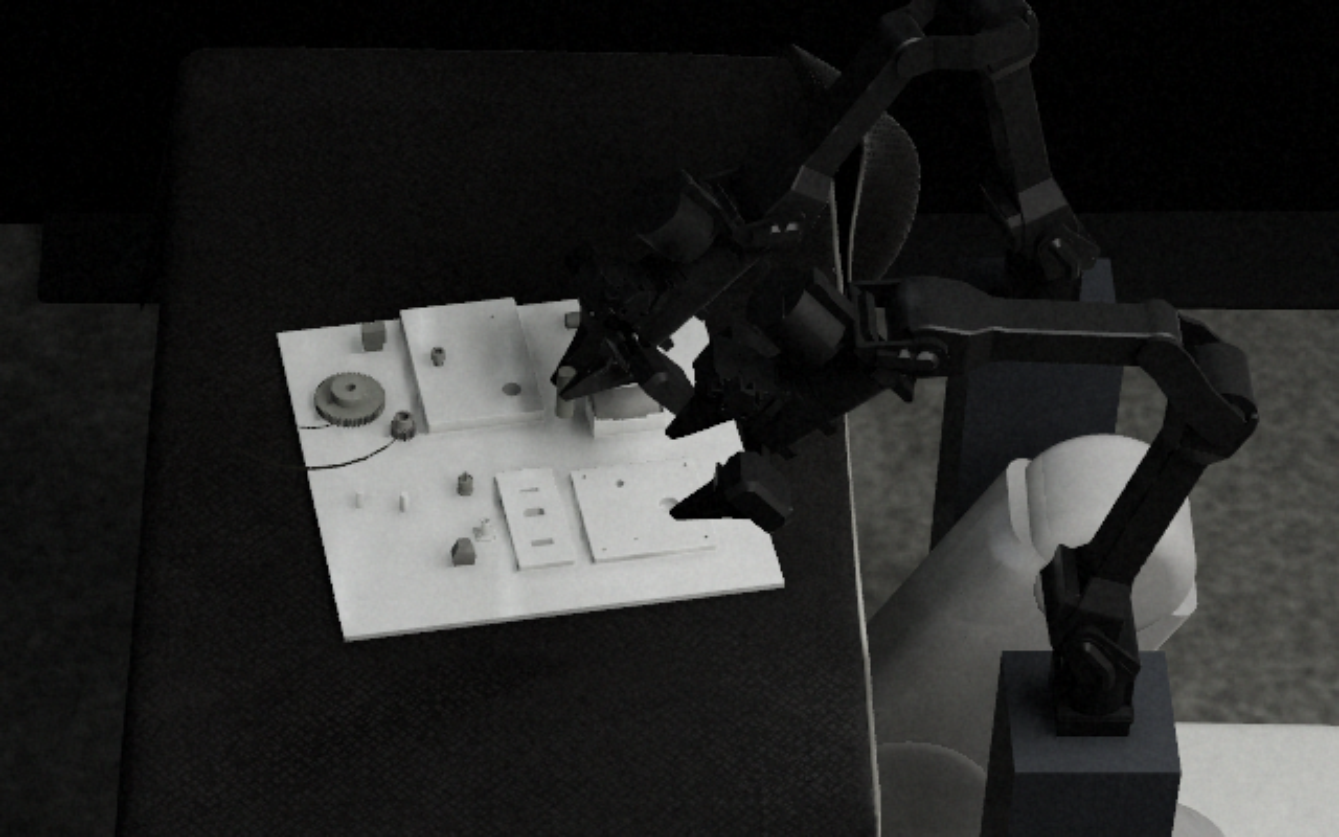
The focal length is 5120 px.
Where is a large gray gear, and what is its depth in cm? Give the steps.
Pixel: (335, 394)
Edge pixels: (313, 399), (384, 399)
Span in pixels = 384 - 313 = 71 px
Physical span ~ 6.3 cm
Depth = focal length * physical span / span in pixels = 5120 * 6.3 / 71 = 454.3 cm
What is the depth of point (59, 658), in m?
5.40
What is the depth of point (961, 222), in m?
5.92
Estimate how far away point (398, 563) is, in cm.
440.9
